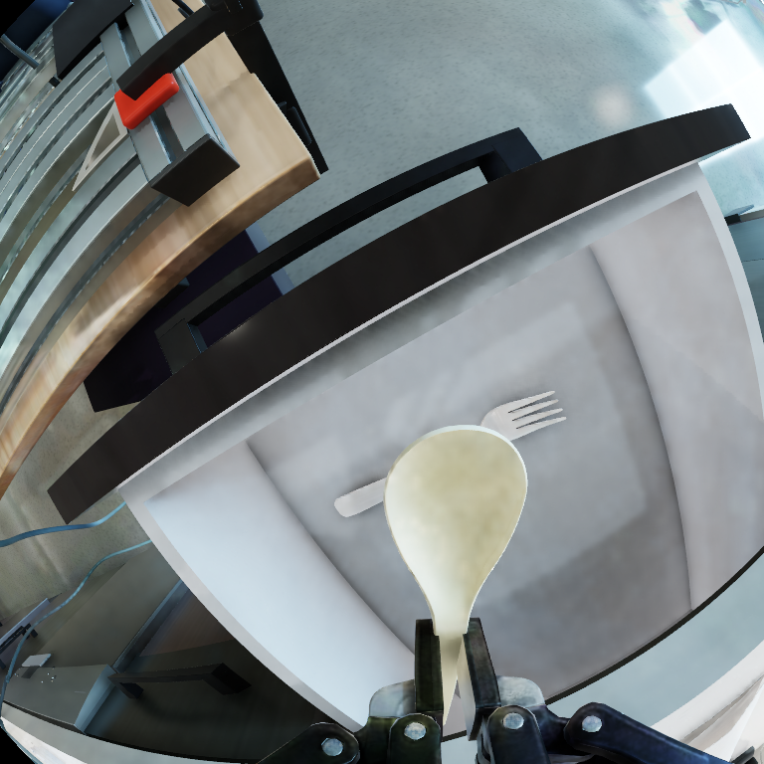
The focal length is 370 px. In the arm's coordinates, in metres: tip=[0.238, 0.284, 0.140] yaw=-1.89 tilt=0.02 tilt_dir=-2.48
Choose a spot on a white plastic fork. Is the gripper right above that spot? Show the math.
White plastic fork: at (497, 419)
Spot straight below the gripper: (421, 472)
Offset right in the picture ≈ 0.053 m
Offset up in the picture ≈ 0.037 m
Picture right, in the arm's axes = (cos(yaw), sin(yaw)) = (cos(-1.89), sin(-1.89)) = (-0.314, -0.949)
Picture up, in the arm's axes = (-sin(yaw), cos(yaw)) = (0.949, -0.314)
Move = offset right × picture right + offset up × picture up = 0.053 × (-0.314, -0.949) + 0.037 × (0.949, -0.314) = (0.018, -0.062) m
Goal = tip + move = (0.238, 0.284) + (0.018, -0.062) = (0.256, 0.222) m
Distance to move = √(0.018² + (-0.062)²) = 0.065 m
Lined up (within 0.02 m)? 0.065 ≥ 0.02, so no
